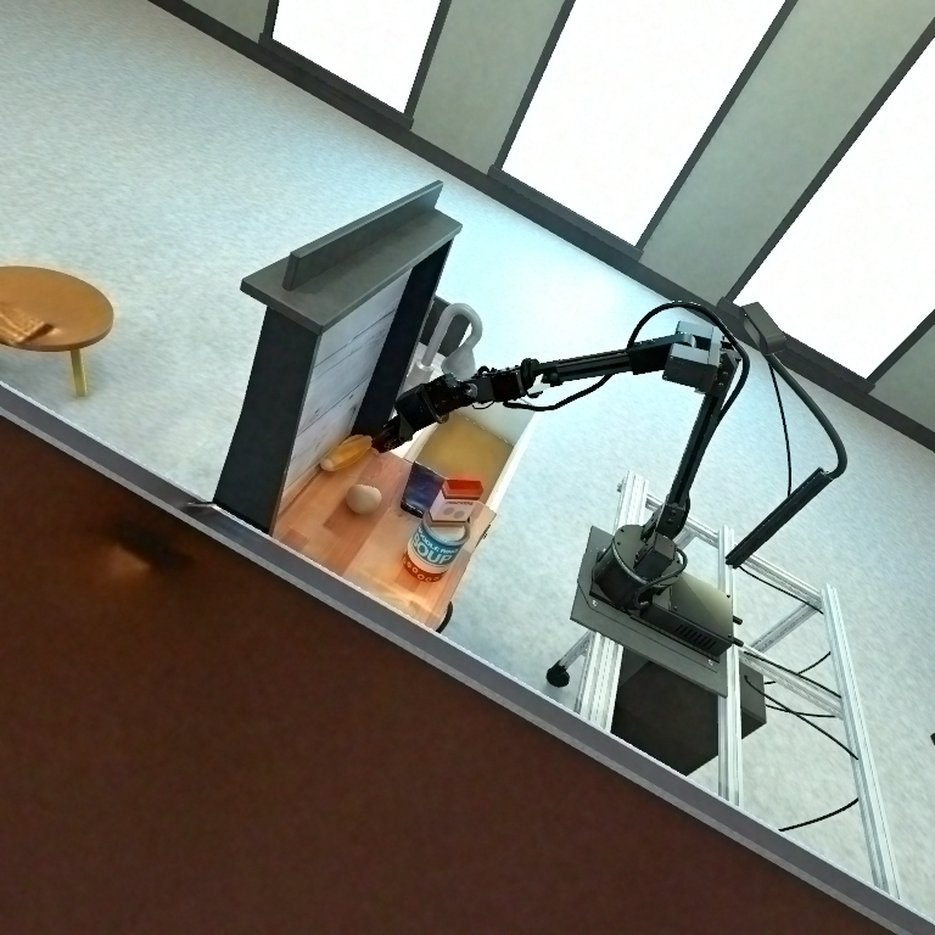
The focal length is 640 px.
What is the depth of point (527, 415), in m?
1.284
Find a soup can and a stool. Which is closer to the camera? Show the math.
Soup can: pixel (436, 542), depth: about 79.8 cm
Stool: pixel (73, 315), depth: about 144.3 cm
Comparison: 79.8 < 144.3
Closer to the camera: soup can
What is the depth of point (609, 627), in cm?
84.2
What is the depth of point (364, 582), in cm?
80.6
